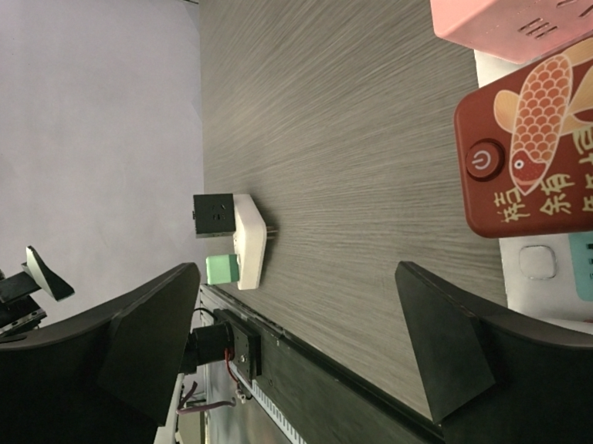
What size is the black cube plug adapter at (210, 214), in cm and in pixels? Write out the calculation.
Physical size ≈ 6.1 cm
Opposite edges: (192, 216), (234, 213)
Size in the image = √((234 − 192)² + (216 − 213)²) = 42 px
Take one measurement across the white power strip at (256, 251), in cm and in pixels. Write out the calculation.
Physical size ≈ 12.7 cm
Opposite edges: (256, 208), (256, 288)
Size in the image = 288 − 208 = 80 px
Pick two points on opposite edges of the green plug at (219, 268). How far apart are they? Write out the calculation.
Physical size ≈ 4.5 cm
Opposite edges: (207, 270), (238, 267)
Size in the image = √((238 − 207)² + (270 − 267)²) = 31 px
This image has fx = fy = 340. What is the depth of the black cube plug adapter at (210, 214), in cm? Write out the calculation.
Depth = focal length × physical size ÷ size in the image = 340 × 6.1 ÷ 42 = 49.4 cm
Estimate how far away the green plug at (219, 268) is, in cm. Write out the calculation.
Depth = focal length × physical size ÷ size in the image = 340 × 4.5 ÷ 31 = 49.4 cm
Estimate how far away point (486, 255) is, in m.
0.218
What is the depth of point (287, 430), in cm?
47.6
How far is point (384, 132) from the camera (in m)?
0.293
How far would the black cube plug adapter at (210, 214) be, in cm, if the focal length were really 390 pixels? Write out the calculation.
Depth = focal length × physical size ÷ size in the image = 390 × 6.1 ÷ 42 = 56.6 cm
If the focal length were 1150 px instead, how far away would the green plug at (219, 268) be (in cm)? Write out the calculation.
Depth = focal length × physical size ÷ size in the image = 1150 × 4.5 ÷ 31 = 166.9 cm
